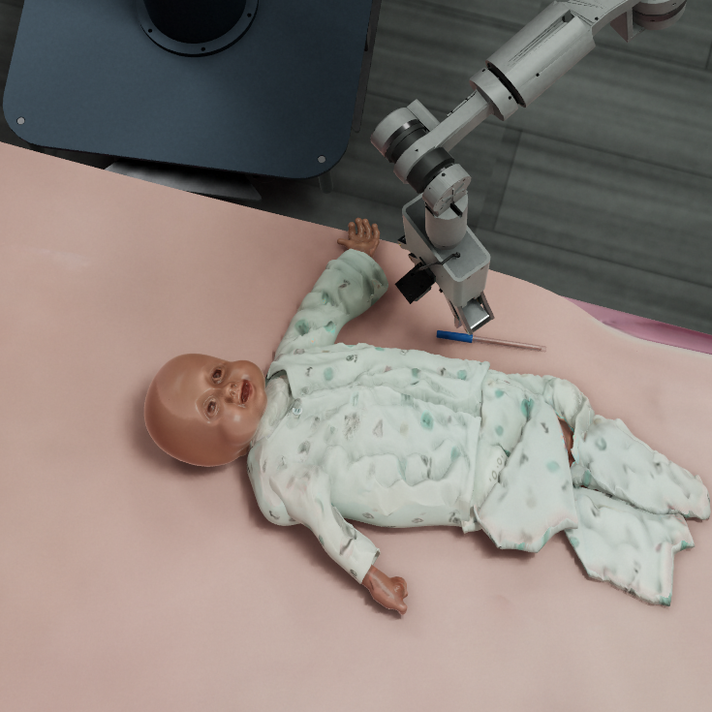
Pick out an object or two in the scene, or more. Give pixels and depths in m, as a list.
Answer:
- baby doll (525,438): 1.860 m

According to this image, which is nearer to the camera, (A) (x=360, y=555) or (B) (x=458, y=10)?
(A) (x=360, y=555)

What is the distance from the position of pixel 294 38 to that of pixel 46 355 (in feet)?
2.698

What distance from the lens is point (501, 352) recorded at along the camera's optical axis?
6.393 feet

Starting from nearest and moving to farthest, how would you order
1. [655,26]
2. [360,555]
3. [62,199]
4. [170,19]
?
[655,26]
[360,555]
[62,199]
[170,19]

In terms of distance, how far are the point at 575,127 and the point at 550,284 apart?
0.892 ft

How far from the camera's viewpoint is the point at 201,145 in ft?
8.377

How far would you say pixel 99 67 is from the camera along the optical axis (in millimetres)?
2594

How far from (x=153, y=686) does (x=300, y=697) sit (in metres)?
0.161

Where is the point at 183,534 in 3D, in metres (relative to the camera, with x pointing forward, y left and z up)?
(1.913, 0.191, -0.198)

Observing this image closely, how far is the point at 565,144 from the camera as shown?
2804mm

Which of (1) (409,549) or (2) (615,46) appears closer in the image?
(1) (409,549)

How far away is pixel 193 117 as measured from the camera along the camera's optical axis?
256.6 cm

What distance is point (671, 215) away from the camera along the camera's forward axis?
2764 millimetres

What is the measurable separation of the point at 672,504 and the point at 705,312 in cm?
90.1

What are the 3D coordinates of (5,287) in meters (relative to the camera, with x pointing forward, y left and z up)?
(1.998, 0.407, 0.080)

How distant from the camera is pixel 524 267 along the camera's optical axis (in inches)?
108.42

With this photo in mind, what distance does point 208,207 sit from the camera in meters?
2.011
